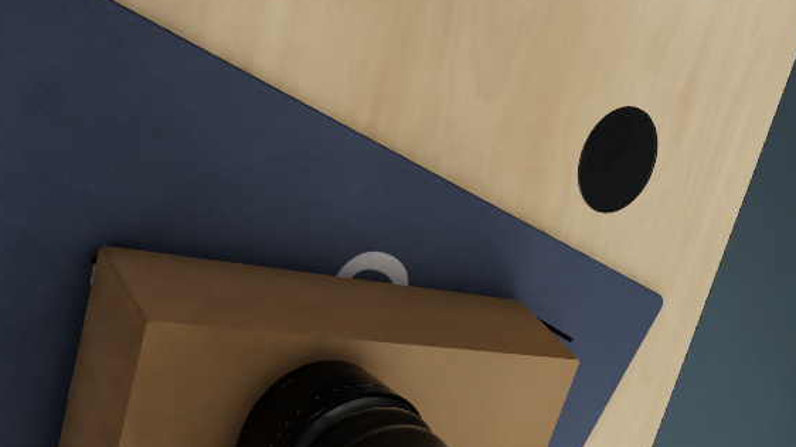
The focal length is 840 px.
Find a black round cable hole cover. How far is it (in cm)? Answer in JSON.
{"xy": [604, 167], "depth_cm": 43.1}
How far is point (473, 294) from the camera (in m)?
0.407
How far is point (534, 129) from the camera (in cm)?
39.6
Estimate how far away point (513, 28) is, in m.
0.368
